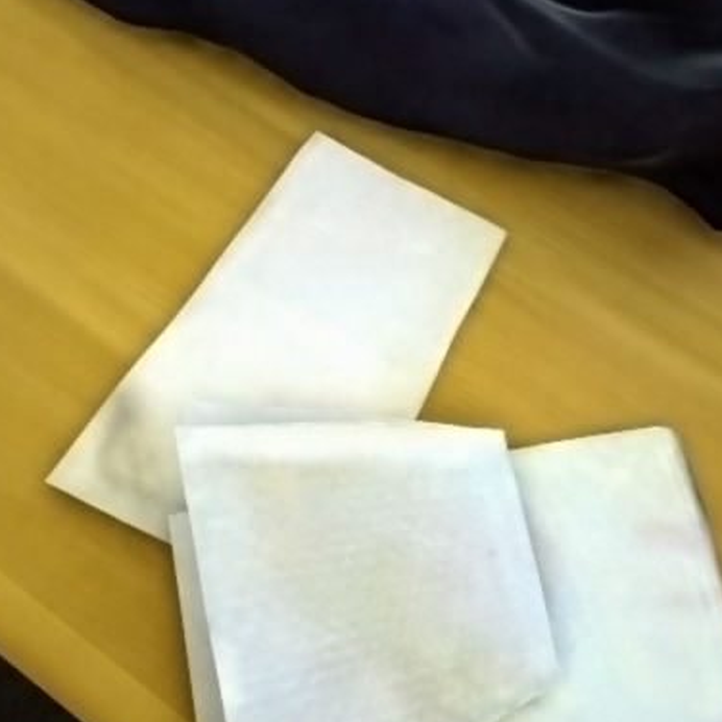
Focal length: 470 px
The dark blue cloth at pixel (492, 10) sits 225 mm from the camera.
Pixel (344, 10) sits 219 mm from the camera.
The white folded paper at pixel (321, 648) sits 154 mm from the camera.
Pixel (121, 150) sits 245 mm from the camera.
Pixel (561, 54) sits 220 mm from the camera.
